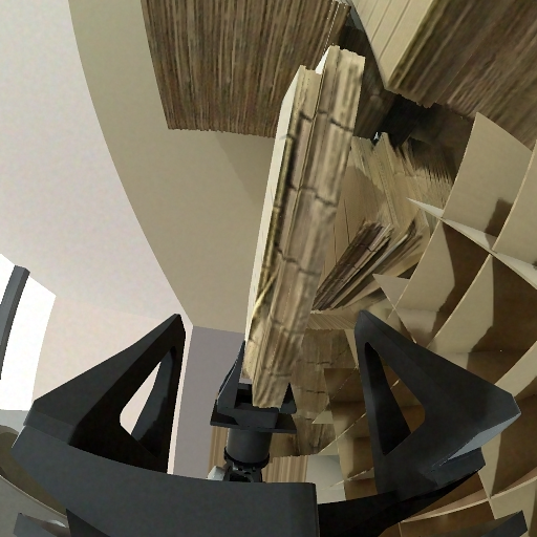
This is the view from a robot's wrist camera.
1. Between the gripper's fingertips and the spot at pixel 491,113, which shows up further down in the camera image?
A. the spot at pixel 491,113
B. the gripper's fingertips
B
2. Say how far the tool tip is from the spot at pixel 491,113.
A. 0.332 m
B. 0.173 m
A
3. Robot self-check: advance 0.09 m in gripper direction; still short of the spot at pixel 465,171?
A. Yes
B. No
B
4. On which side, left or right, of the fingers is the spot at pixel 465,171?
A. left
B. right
B
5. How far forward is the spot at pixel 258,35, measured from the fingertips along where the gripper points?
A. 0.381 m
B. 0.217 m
A
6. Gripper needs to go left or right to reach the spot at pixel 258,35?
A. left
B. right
A
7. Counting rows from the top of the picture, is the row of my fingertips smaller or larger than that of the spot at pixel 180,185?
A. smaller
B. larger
B
